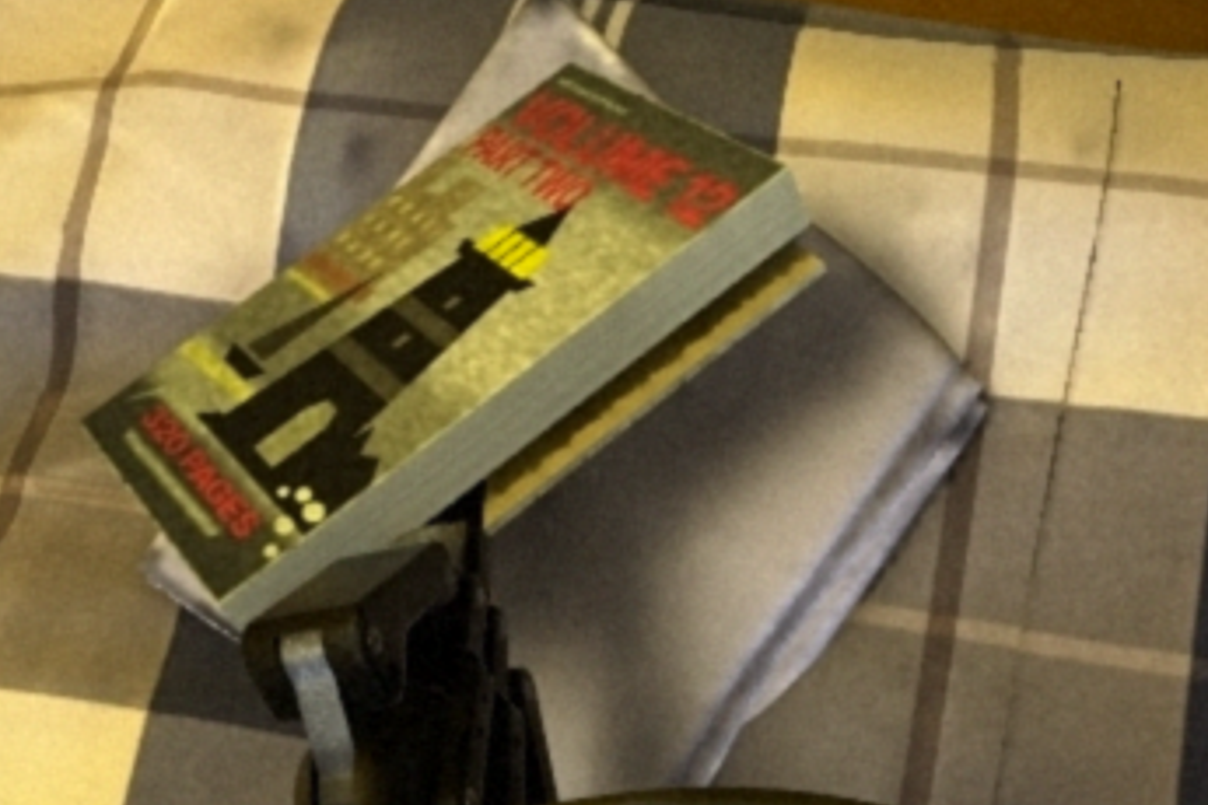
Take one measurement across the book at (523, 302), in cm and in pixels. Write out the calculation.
True size ≈ 17.1 cm
Opposite edges: (179, 555), (741, 143)
Apparent size = √((741 − 179)² + (555 − 143)²) = 697 px
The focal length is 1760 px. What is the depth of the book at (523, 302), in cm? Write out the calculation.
Depth = focal length × true size / apparent size = 1760 × 17.1 / 697 = 43.2 cm
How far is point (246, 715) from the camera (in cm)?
55.4
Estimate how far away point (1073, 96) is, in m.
0.58
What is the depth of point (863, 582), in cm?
54.7
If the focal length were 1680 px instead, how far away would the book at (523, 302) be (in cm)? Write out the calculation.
Depth = focal length × true size / apparent size = 1680 × 17.1 / 697 = 41.2 cm
